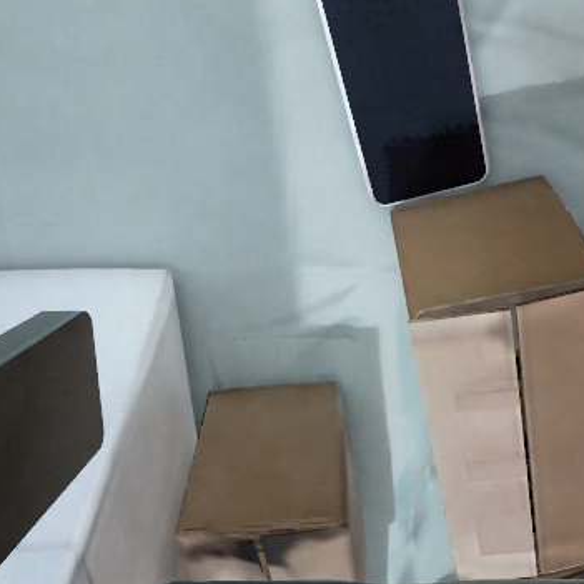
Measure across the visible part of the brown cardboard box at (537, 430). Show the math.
Actual size ≈ 25.1 cm
Edges: (491, 186), (564, 566)
Size in pixels = √((564 − 491)² + (566 − 186)²) = 387 px
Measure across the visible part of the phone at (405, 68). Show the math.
Actual size ≈ 7.9 cm
Edges: (339, 85), (470, 52)
Size in pixels = √((470 − 339)² + (85 − 52)²) = 135 px
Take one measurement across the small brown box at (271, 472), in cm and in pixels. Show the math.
Actual size ≈ 14.2 cm
Edges: (271, 384), (271, 574)
Size in pixels = 574 − 384 = 190 px
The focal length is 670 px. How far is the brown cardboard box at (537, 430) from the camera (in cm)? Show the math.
Distance from the camera = focal length × actual size / size in pixels = 670 × 25.1 / 387 = 43.5 cm
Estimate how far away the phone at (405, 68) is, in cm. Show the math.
Distance from the camera = focal length × actual size / size in pixels = 670 × 7.9 / 135 = 39.2 cm
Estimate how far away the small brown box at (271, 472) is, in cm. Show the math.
Distance from the camera = focal length × actual size / size in pixels = 670 × 14.2 / 190 = 50.1 cm
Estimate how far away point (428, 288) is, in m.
0.362
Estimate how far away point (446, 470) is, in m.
0.387
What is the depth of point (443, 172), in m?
0.429
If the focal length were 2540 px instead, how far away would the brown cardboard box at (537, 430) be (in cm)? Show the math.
Distance from the camera = focal length × actual size / size in pixels = 2540 × 25.1 / 387 = 164.7 cm
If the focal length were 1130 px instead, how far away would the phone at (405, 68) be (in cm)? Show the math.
Distance from the camera = focal length × actual size / size in pixels = 1130 × 7.9 / 135 = 66.1 cm
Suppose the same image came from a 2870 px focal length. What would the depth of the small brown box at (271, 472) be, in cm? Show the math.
Distance from the camera = focal length × actual size / size in pixels = 2870 × 14.2 / 190 = 214.5 cm
